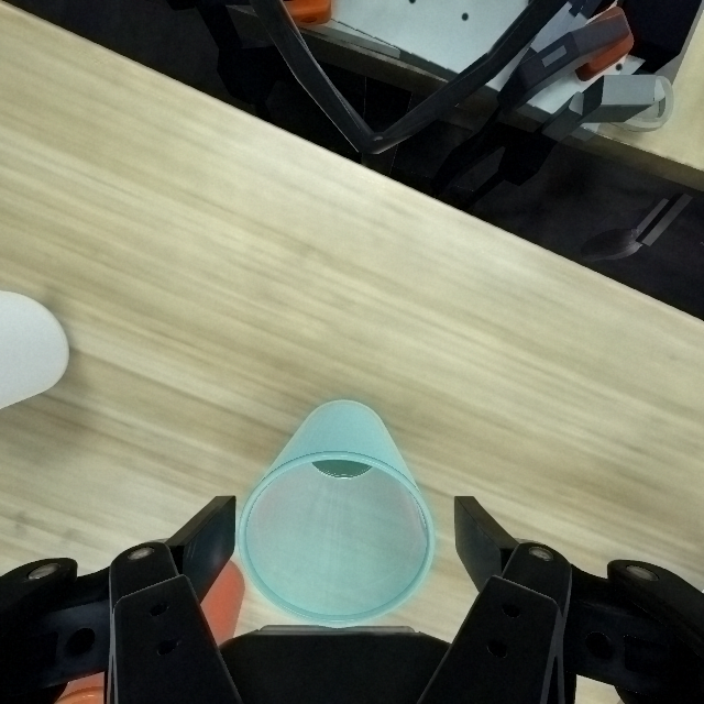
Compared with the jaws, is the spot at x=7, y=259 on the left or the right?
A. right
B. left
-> B. left
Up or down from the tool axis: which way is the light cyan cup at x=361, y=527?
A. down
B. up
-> A. down
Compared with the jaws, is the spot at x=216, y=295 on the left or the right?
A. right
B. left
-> B. left
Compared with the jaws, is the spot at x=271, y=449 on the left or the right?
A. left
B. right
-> A. left
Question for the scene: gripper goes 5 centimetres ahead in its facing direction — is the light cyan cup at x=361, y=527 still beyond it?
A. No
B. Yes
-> A. No
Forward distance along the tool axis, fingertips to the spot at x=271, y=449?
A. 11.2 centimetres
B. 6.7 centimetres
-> B. 6.7 centimetres
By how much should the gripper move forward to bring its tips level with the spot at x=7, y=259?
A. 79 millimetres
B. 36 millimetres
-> B. 36 millimetres
